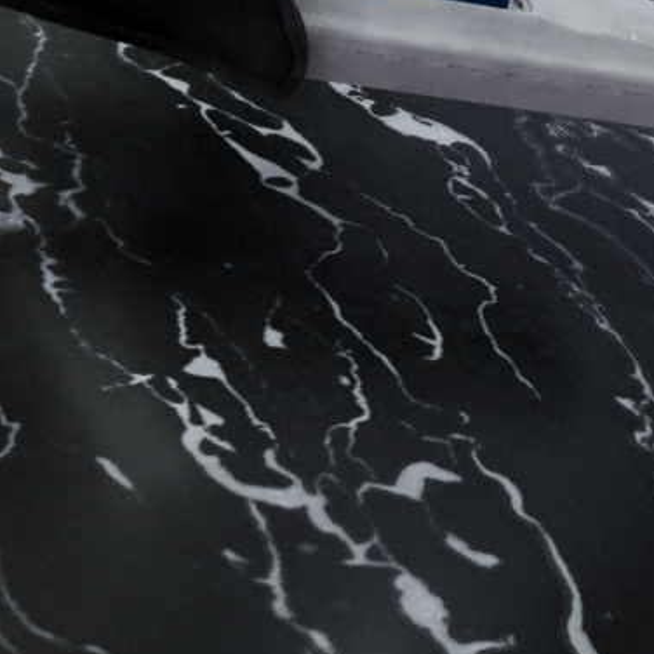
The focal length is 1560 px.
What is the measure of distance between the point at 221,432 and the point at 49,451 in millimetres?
35

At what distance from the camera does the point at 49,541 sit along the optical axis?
27.5 centimetres

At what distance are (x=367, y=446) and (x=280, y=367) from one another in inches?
1.07

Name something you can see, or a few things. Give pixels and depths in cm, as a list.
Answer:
- white remote control [541, 56]: 36.3 cm

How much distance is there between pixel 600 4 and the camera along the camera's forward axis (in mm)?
382

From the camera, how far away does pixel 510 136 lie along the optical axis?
45.2cm

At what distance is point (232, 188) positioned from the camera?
1.261 ft

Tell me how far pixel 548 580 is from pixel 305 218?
4.76 inches

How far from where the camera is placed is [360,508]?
30.3 cm

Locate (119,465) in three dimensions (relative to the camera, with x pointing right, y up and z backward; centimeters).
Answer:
(-3.8, -2.6, -29.5)

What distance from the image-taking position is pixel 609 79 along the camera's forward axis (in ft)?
1.204

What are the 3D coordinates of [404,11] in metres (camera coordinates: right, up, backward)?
(0.018, 0.073, -0.355)

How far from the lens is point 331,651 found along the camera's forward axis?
27.2cm

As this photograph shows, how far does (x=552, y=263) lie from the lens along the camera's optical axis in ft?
1.310
